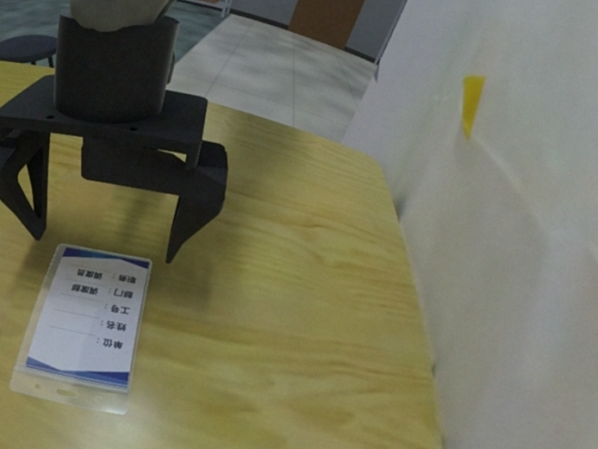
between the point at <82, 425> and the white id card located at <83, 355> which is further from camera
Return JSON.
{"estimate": "white id card located at <83, 355>"}
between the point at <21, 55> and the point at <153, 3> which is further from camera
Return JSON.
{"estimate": "point at <21, 55>"}
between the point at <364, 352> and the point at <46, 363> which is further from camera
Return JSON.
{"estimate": "point at <364, 352>"}
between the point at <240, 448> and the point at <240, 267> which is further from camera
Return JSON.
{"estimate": "point at <240, 267>"}
